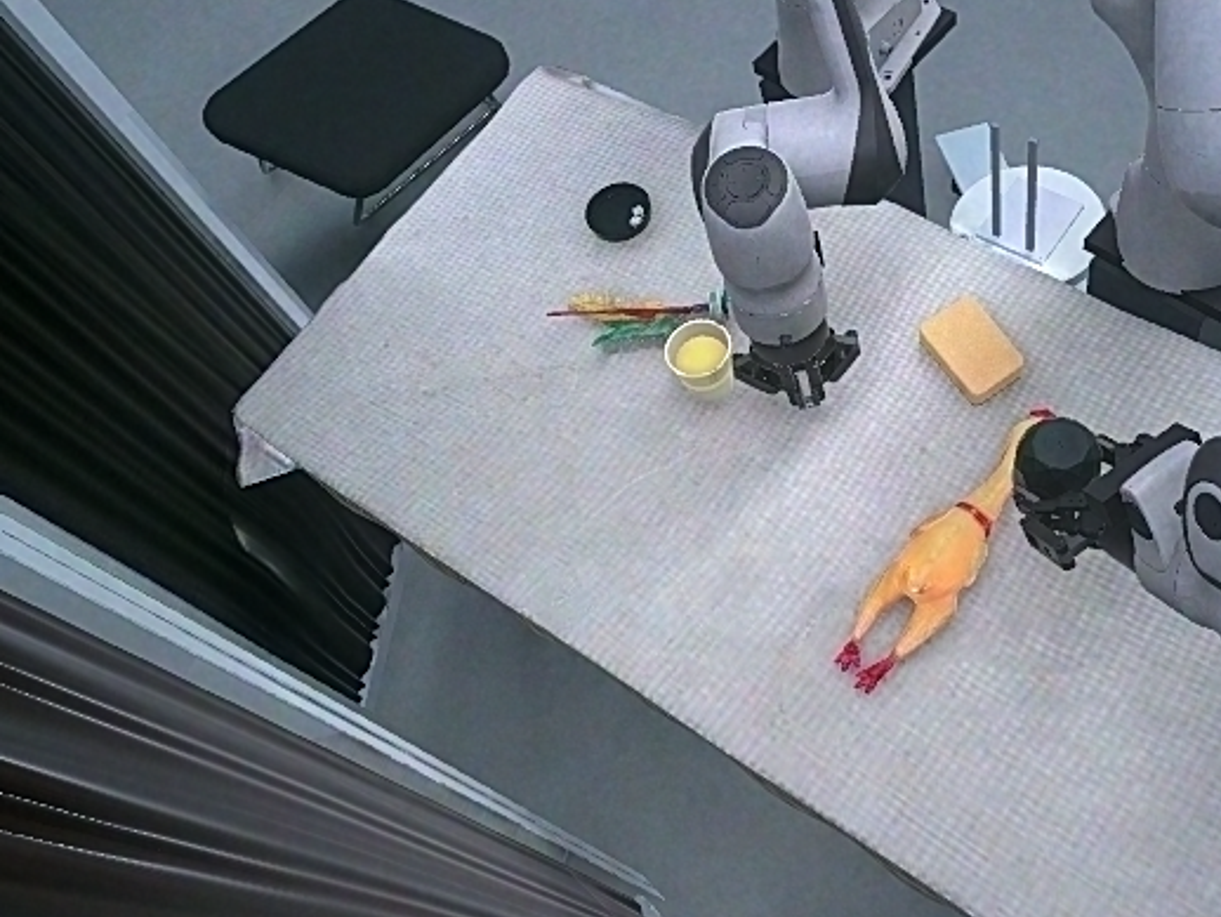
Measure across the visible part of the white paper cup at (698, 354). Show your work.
Real span ≈ 8.6 cm
Edge pixels: (698, 321), (698, 400)
Apparent span = 400 − 321 = 79 px
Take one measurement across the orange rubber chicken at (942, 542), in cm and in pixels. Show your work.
Real span ≈ 7.3 cm
Edge pixels: (917, 525), (980, 567)
Apparent span = √((980 − 917)² + (567 − 525)²) = 76 px
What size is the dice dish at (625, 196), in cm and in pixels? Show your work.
Real span ≈ 8.1 cm
Edge pixels: (587, 223), (650, 202)
Apparent span = √((650 − 587)² + (223 − 202)²) = 66 px
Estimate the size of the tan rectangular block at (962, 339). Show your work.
Real span ≈ 11.0 cm
Edge pixels: (940, 312), (1003, 388)
Apparent span = √((1003 − 940)² + (388 − 312)²) = 99 px
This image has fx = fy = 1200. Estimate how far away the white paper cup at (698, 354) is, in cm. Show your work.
Depth = focal length × real span / apparent span = 1200 × 8.6 / 79 = 130.6 cm
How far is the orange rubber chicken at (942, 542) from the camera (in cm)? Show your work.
Depth = focal length × real span / apparent span = 1200 × 7.3 / 76 = 115.3 cm
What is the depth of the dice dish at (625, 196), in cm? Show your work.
Depth = focal length × real span / apparent span = 1200 × 8.1 / 66 = 147.3 cm
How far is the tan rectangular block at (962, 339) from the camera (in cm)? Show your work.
Depth = focal length × real span / apparent span = 1200 × 11.0 / 99 = 133.3 cm
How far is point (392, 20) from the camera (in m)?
2.116
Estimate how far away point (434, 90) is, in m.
2.011
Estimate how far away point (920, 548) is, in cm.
114.0
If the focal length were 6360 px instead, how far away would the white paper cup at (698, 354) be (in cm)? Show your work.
Depth = focal length × real span / apparent span = 6360 × 8.6 / 79 = 692.4 cm
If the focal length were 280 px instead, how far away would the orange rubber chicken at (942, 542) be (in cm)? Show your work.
Depth = focal length × real span / apparent span = 280 × 7.3 / 76 = 26.9 cm
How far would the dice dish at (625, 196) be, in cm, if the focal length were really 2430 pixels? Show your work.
Depth = focal length × real span / apparent span = 2430 × 8.1 / 66 = 298.2 cm
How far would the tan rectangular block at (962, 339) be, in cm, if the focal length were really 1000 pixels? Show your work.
Depth = focal length × real span / apparent span = 1000 × 11.0 / 99 = 111.1 cm
